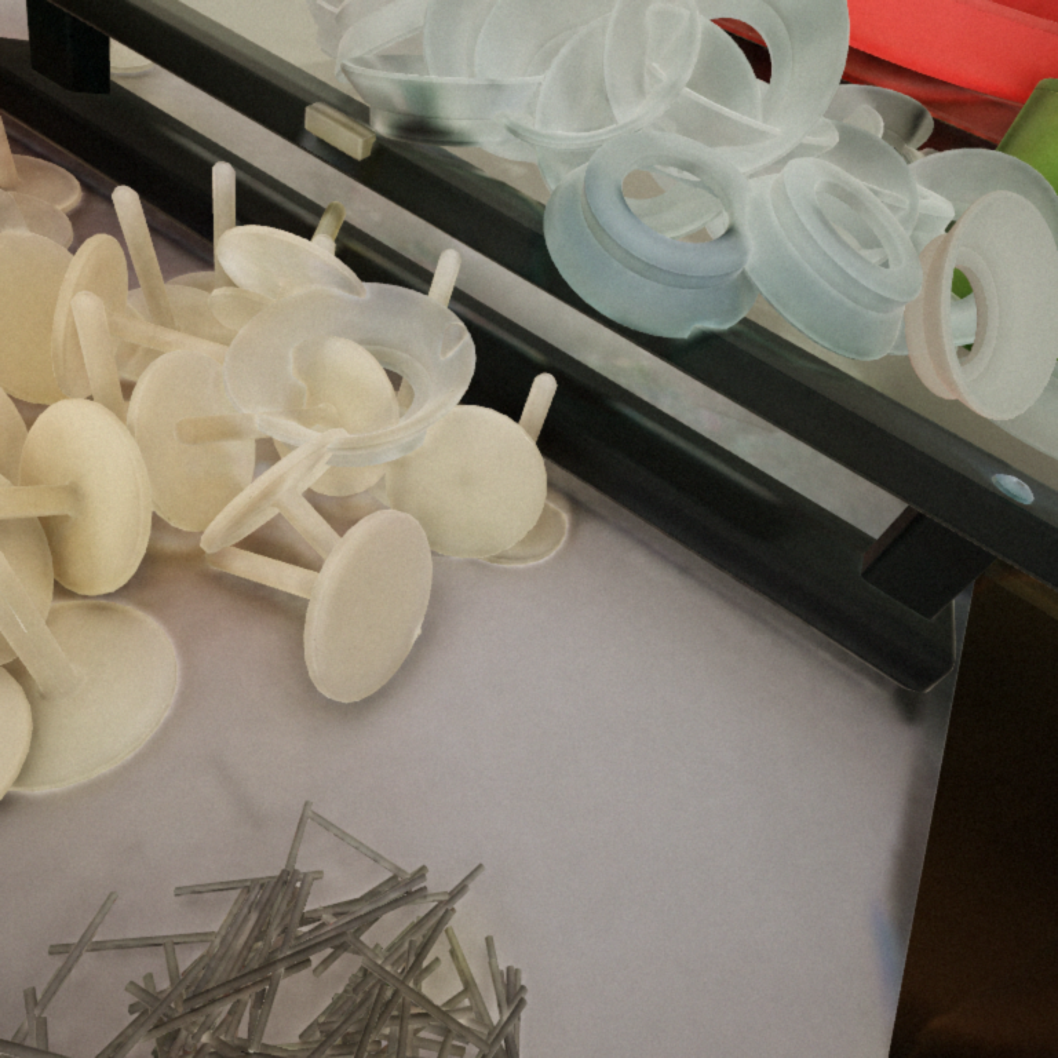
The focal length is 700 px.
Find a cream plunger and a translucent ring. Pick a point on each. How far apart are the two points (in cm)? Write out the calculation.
Cream plunger: pixel (94, 540), depth ≈ 12.2 cm
Translucent ring: pixel (1017, 343), depth ≈ 17.3 cm
Offset in the image plane ≈ 20.3 cm
Depth offset = 17.3 − 12.2 = 5.1 cm
Distance = √(offset in the image plane² + depth offset²) = √(20.3² + 5.1²) = 20.9 cm
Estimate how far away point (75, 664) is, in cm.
12.0
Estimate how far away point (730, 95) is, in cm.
15.6
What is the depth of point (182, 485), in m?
0.131
